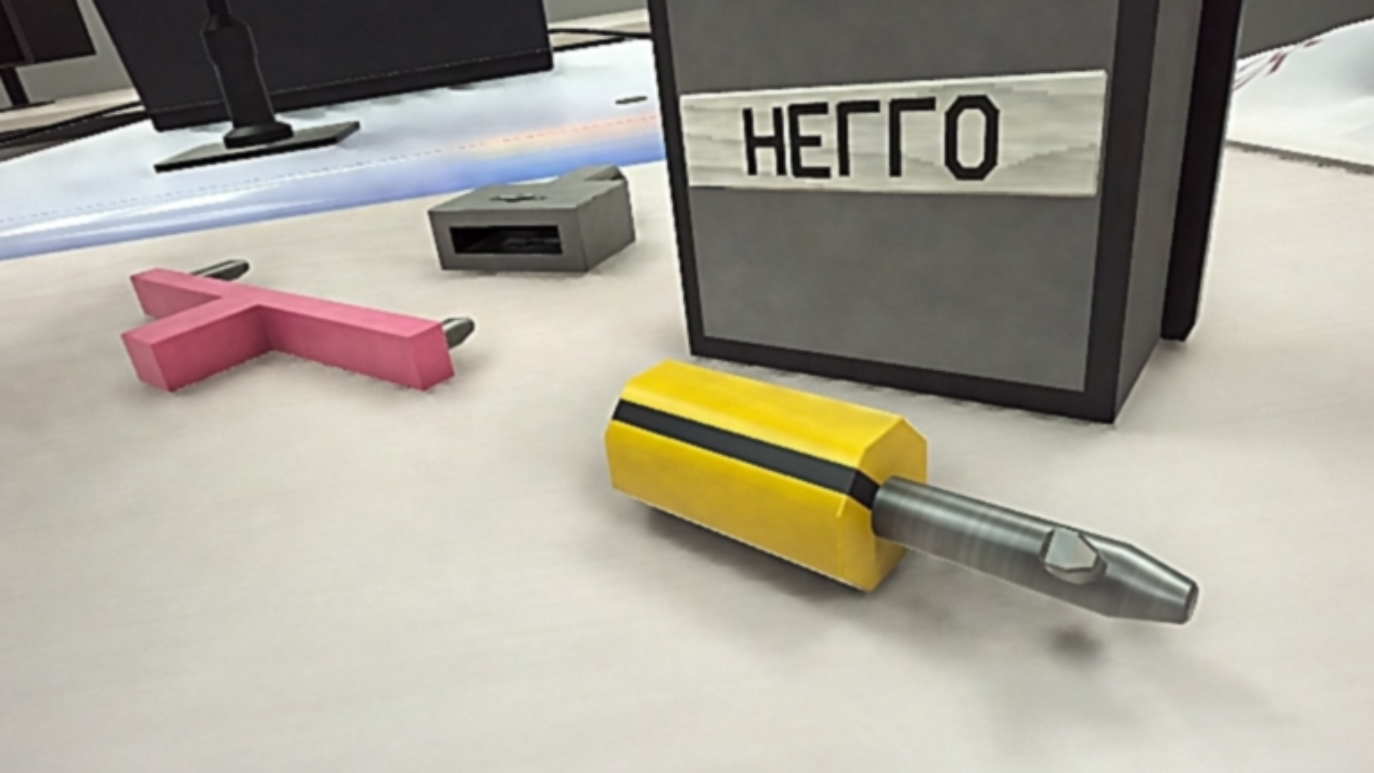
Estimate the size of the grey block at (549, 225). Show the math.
Actual size ≈ 4.7 cm
Edge pixels: (436, 247), (631, 211)
Size in the image = √((631 − 436)² + (247 − 211)²) = 198 px
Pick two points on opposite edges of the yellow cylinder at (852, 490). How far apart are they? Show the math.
Actual size ≈ 5.4 cm
Edge pixels: (619, 397), (1184, 623)
Size in the image = √((1184 − 619)² + (623 − 397)²) = 609 px
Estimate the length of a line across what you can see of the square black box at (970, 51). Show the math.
Actual size ≈ 7.4 cm
Edge pixels: (647, 3), (1232, 90)
Size in the image = √((1232 − 647)² + (90 − 3)²) = 591 px
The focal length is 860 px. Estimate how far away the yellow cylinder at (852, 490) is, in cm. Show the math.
Distance from the camera = focal length × actual size / size in the image = 860 × 5.4 / 609 = 7.6 cm
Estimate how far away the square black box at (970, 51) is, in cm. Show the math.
Distance from the camera = focal length × actual size / size in the image = 860 × 7.4 / 591 = 10.8 cm
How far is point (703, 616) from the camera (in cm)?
8.3
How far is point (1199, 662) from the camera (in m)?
0.070
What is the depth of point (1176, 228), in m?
0.114
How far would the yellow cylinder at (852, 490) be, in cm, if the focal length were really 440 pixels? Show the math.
Distance from the camera = focal length × actual size / size in the image = 440 × 5.4 / 609 = 3.9 cm
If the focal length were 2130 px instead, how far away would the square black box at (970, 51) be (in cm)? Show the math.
Distance from the camera = focal length × actual size / size in the image = 2130 × 7.4 / 591 = 26.7 cm
